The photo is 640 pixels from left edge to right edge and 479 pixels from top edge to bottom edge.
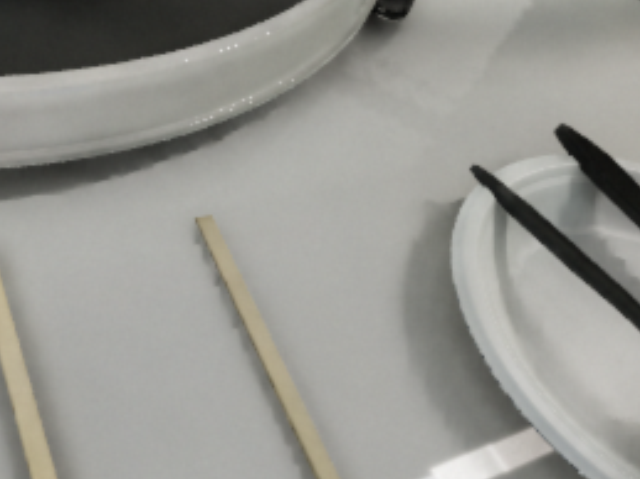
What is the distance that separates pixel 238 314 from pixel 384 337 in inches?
1.85

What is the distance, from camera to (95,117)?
0.182 meters

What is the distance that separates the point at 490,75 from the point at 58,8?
19.8cm

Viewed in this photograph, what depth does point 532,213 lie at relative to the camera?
234mm

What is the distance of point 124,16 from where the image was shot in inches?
8.74

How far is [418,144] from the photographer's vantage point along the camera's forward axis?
27.1 centimetres

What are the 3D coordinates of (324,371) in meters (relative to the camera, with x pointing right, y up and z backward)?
(-0.002, -0.041, -0.183)

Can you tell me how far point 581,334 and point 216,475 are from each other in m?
0.136

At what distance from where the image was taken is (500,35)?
349 millimetres

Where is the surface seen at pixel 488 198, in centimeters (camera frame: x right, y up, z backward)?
(5.0, 1.1, -23.7)

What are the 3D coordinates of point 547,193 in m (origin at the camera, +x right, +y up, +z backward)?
(0.073, 0.013, -0.259)

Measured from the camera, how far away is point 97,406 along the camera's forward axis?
146 millimetres

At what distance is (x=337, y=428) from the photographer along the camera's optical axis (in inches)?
6.77

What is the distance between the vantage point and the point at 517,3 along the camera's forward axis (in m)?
0.377

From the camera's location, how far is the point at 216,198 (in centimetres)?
21.2

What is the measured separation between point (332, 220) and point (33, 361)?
0.388ft
